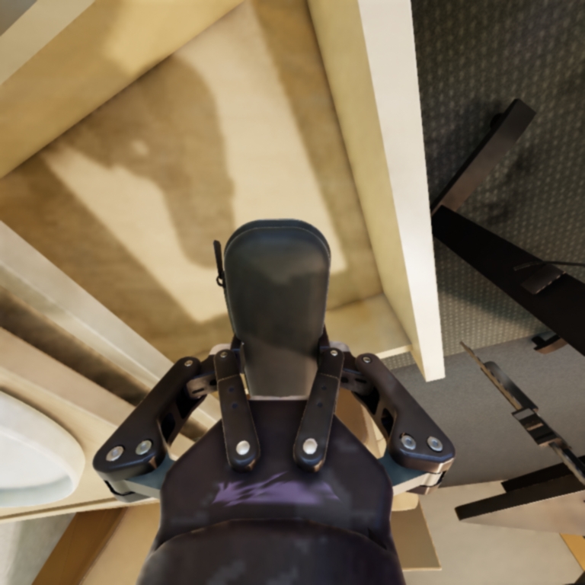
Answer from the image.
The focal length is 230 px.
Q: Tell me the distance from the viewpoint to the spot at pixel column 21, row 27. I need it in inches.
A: 4.5 in
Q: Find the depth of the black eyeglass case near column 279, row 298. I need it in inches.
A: 5.0 in
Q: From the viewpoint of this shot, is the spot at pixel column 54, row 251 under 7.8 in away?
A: nope
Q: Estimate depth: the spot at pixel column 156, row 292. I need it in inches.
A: 12.9 in
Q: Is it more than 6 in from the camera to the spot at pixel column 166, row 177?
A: yep
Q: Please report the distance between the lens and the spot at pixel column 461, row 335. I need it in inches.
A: 46.6 in
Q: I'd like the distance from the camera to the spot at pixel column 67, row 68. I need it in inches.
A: 5.5 in
